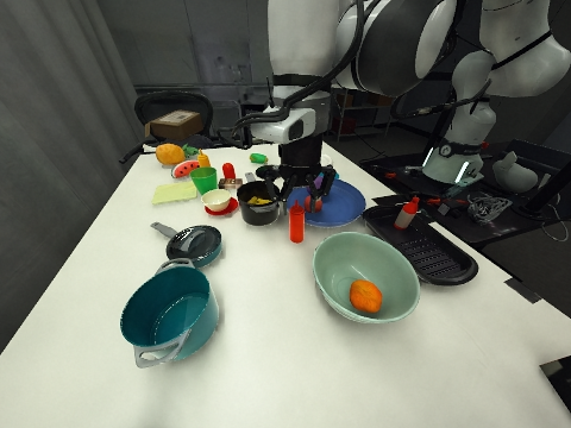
Find the distance between the orange fruit at [362, 289] and the camera. [mm] -> 312 millimetres.
Tell me the distance from the viewpoint to the teal pot at [148, 318]. [mm] -> 308 millimetres.
Seen from the camera, which is farther off, the red sauce bottle at [412, 206] or the bowl at [336, 271]? -> The red sauce bottle.
Roughly how much farther back than the black pot at [257, 214] is the spot at pixel [93, 115]? [mm] -> 653 millimetres.
Would you say the red ketchup squeeze bottle at [296, 212] lies more than 600 millimetres from where the camera is? Write 1 for yes and 0 for no. -> 0
which one is more distant the spot at pixel [445, 152] or the spot at pixel [302, 140] -> The spot at pixel [445, 152].
Which one is deeper in the image, the spot at pixel [87, 200] or the spot at pixel [330, 395]? -> The spot at pixel [87, 200].
What's the length of the vector from the spot at pixel [93, 115] to the bowl at [336, 271]? [mm] -> 1573 millimetres.
